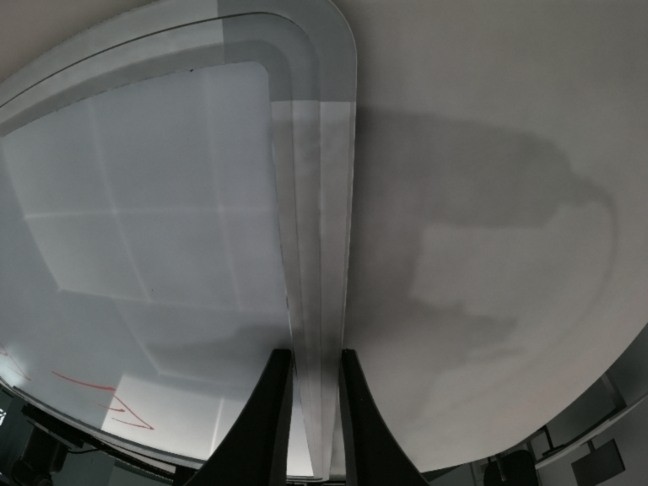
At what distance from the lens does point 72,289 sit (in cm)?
8.6

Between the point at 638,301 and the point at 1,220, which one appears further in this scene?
the point at 638,301

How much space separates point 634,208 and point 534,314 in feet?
0.256

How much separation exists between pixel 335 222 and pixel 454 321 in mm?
83

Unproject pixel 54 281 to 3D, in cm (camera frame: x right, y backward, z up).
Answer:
(-11.6, -8.4, -1.7)

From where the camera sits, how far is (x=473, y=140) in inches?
2.77

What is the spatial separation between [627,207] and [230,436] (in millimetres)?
183

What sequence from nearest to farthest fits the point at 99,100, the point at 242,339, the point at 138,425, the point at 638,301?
the point at 99,100 < the point at 242,339 < the point at 638,301 < the point at 138,425

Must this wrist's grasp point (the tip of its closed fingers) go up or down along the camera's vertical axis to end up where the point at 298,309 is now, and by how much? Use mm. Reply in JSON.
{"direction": "up", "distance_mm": 27}

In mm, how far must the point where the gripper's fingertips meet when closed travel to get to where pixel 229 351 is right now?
35

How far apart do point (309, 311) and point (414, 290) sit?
41 mm

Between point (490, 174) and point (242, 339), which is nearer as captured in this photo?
point (490, 174)

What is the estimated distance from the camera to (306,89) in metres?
0.052

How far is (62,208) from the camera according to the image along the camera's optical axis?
66 millimetres

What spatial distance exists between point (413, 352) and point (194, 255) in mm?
105

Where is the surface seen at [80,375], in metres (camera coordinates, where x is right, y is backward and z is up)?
(-0.172, -0.136, -0.094)

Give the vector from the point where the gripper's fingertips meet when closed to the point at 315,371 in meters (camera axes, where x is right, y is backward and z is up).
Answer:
(-0.001, -0.001, -0.004)

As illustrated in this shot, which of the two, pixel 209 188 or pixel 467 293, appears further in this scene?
pixel 467 293

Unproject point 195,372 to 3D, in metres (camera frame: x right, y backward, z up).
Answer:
(-0.059, -0.113, -0.059)

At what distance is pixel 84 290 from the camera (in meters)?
0.086

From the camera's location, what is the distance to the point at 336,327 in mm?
86

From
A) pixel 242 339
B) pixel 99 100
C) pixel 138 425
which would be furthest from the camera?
pixel 138 425

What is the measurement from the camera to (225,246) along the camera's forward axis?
7.5 cm

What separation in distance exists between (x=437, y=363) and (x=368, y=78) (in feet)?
0.439

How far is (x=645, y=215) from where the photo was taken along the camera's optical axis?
82 mm

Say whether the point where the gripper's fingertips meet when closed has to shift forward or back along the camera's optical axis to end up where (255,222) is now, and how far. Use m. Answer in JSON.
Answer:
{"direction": "back", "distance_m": 0.035}

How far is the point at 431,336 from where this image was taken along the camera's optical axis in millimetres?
118
